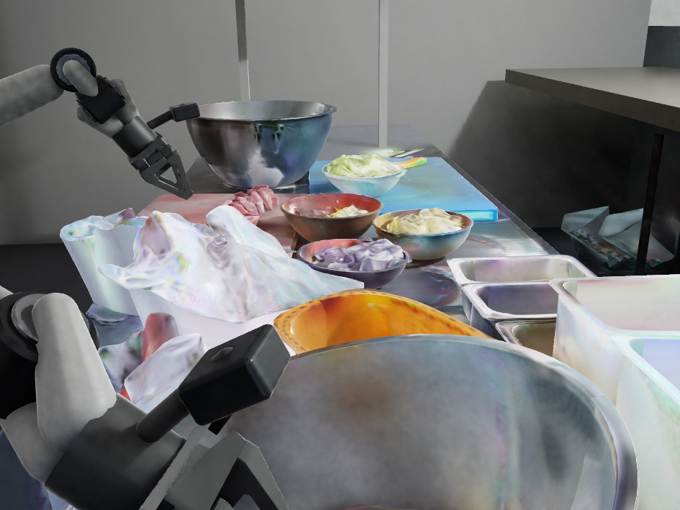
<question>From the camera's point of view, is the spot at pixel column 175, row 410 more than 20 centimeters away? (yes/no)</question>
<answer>yes</answer>
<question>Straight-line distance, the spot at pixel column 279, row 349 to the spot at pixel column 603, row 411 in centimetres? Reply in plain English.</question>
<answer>It's about 17.4 centimeters.</answer>
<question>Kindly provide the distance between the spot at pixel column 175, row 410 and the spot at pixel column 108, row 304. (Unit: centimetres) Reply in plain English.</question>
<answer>I'd say 64.3 centimeters.</answer>
